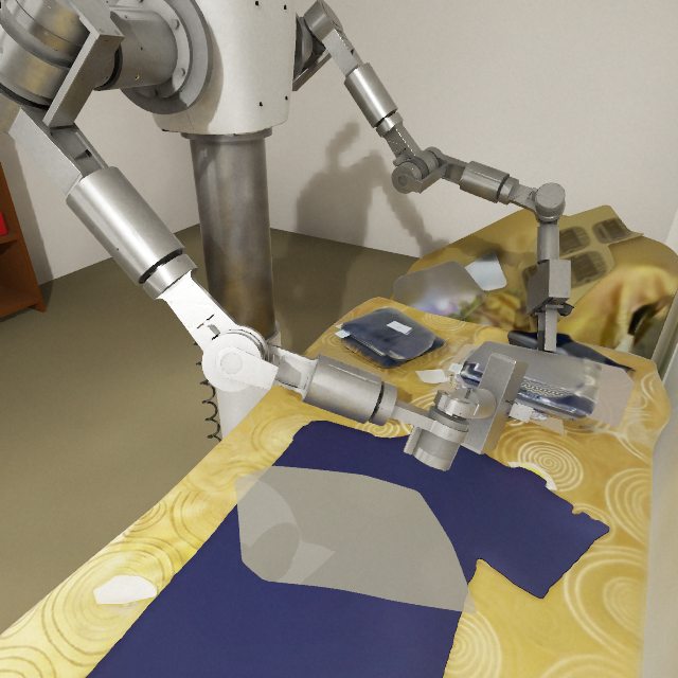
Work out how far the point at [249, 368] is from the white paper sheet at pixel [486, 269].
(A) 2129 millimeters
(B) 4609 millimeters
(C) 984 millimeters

(A)

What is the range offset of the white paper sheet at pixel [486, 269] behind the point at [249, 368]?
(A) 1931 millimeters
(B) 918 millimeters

(A)

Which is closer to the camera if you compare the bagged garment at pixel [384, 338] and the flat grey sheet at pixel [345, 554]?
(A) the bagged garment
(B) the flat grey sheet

(B)

